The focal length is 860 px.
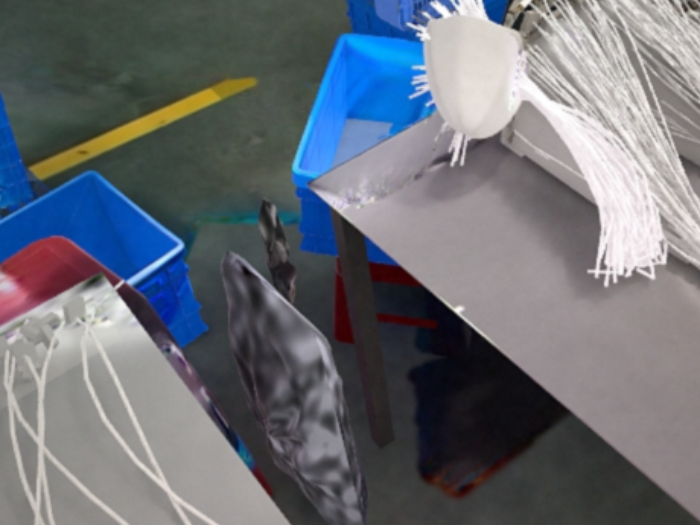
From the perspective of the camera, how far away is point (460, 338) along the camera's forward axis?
200.8 centimetres

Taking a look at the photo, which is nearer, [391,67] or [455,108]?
[455,108]

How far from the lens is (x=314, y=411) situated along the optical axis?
4.573ft

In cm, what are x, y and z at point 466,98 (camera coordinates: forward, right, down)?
(118.9, 16.1, -22.8)

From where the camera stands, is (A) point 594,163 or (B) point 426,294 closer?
(A) point 594,163

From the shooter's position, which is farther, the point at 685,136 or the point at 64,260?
the point at 64,260

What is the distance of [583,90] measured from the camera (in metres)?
1.265

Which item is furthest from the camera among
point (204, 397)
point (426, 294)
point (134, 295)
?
point (426, 294)

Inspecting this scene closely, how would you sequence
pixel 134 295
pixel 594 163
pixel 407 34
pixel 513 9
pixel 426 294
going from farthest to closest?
pixel 407 34 > pixel 426 294 > pixel 134 295 > pixel 513 9 > pixel 594 163

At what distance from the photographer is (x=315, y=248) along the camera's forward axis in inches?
70.30

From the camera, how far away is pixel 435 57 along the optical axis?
1.236m

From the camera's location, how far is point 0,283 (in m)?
1.484

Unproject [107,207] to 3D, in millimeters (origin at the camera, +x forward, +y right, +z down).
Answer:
(2234, -619, -140)

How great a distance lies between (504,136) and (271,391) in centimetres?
56.0

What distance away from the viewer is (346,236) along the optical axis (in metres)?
1.425

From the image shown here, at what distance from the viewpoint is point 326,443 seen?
1466mm

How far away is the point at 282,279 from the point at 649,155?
25.39 inches

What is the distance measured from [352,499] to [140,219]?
867mm

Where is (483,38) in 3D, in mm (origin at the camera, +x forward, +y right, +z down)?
(1215, 189, -317)

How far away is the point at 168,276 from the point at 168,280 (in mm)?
21

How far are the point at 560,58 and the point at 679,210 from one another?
29.9cm

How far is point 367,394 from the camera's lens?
5.785 ft

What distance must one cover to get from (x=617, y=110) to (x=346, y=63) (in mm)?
899
